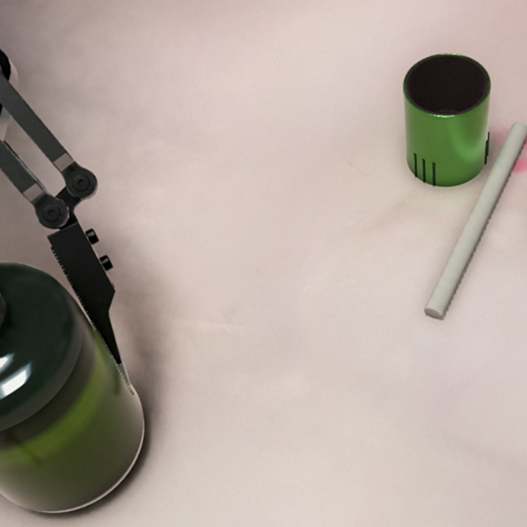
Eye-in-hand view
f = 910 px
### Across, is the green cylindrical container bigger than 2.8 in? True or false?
false

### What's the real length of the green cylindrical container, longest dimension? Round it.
2 in

